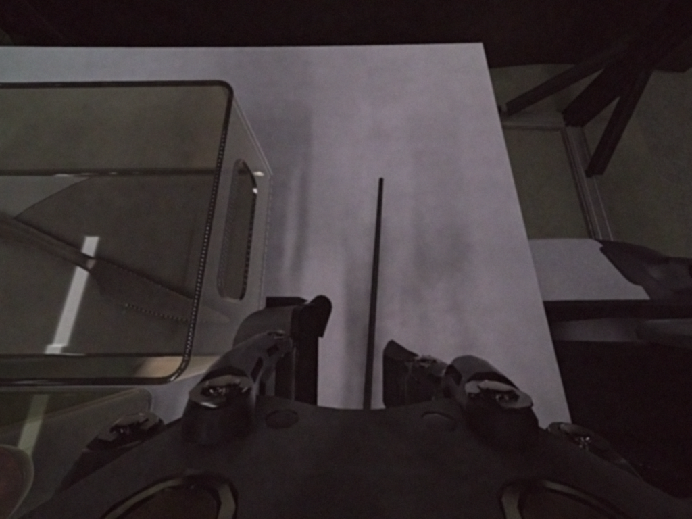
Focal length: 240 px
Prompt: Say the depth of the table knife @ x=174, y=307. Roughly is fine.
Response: Estimated at 16 cm.

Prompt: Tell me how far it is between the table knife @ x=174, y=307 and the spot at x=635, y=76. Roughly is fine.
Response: My estimate is 141 cm.

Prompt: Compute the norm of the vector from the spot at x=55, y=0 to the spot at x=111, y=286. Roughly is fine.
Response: Approximately 150 cm.

